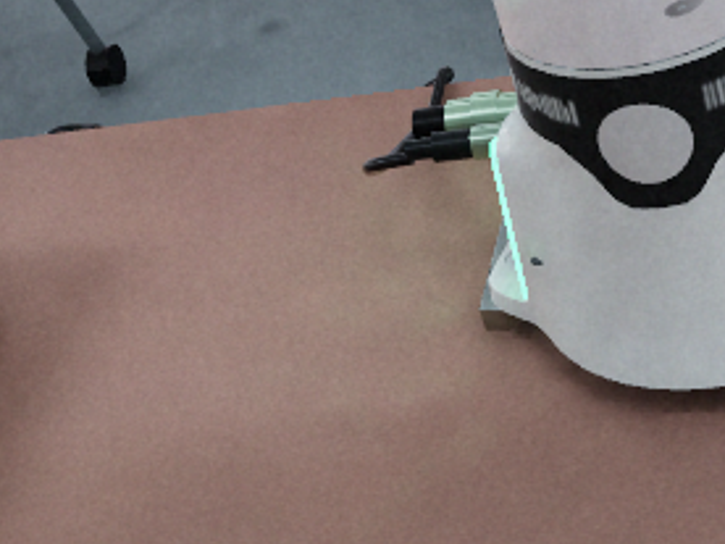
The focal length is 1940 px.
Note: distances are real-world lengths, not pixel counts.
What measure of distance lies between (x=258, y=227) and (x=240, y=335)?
0.085 m

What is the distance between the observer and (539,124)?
2.425ft

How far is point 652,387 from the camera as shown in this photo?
2.524 ft

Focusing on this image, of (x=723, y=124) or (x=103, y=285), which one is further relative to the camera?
(x=103, y=285)

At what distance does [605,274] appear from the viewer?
0.758 m

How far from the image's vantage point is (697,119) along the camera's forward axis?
2.314ft

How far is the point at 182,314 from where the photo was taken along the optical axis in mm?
932

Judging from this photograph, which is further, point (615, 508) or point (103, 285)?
point (103, 285)

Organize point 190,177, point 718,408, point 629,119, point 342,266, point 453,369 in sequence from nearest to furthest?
point 629,119 → point 718,408 → point 453,369 → point 342,266 → point 190,177

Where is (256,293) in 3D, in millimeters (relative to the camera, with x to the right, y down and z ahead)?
(-51, 10, 928)

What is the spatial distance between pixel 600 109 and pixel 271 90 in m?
1.954

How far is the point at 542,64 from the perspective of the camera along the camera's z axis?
71.4cm

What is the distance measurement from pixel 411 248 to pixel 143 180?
7.51 inches

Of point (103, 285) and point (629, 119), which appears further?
point (103, 285)

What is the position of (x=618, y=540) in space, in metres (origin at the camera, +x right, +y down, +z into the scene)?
(0.095, 0.100, 0.734)

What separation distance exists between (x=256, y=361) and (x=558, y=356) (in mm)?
143

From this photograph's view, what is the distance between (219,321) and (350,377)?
3.57 inches

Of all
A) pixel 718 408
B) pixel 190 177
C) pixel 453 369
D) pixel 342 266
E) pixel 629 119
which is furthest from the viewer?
pixel 190 177

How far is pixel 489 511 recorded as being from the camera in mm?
765

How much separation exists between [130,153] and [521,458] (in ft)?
1.217

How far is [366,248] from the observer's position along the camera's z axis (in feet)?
3.052

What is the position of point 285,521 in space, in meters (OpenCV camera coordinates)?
(-0.032, 0.102, 0.795)

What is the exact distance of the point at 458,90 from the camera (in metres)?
1.019
